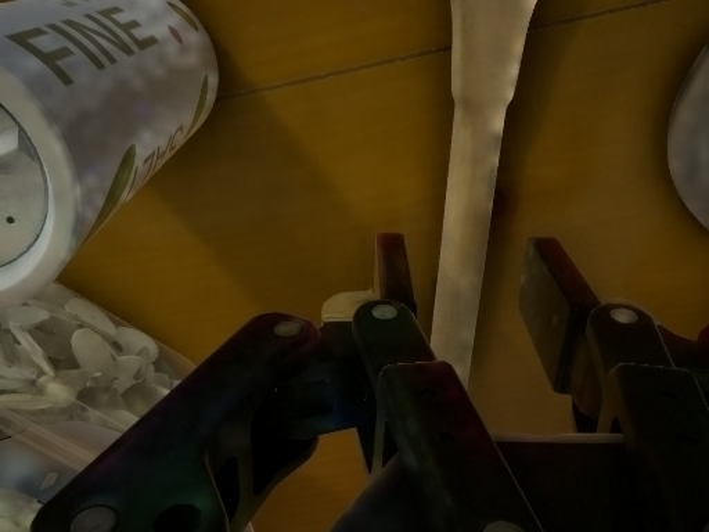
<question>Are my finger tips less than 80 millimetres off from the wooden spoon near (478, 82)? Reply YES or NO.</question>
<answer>YES.</answer>
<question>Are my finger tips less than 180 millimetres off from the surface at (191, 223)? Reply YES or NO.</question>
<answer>YES.</answer>
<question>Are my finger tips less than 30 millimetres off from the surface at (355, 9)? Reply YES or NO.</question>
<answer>NO.</answer>
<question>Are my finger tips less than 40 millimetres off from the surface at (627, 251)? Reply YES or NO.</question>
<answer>NO.</answer>
